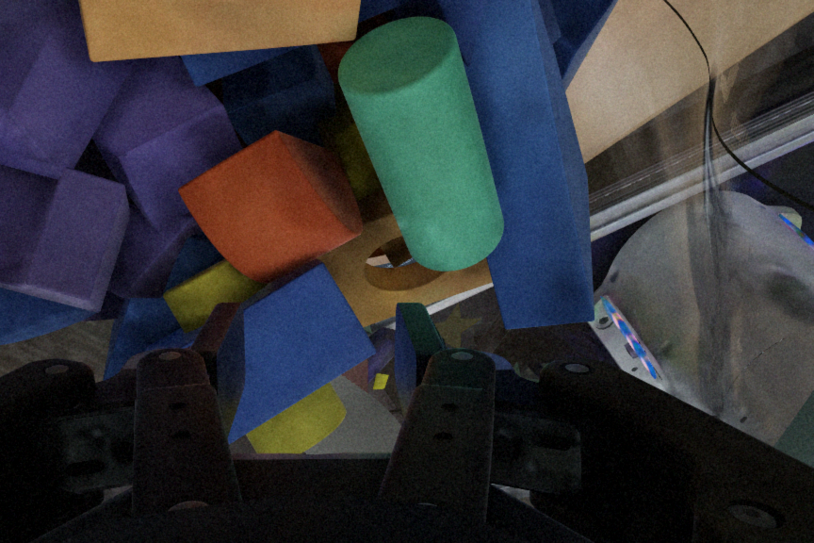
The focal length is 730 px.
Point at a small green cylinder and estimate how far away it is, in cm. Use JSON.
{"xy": [441, 224], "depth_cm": 23.2}
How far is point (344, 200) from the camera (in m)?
0.257
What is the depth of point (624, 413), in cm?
11.0
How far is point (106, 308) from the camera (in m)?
0.299
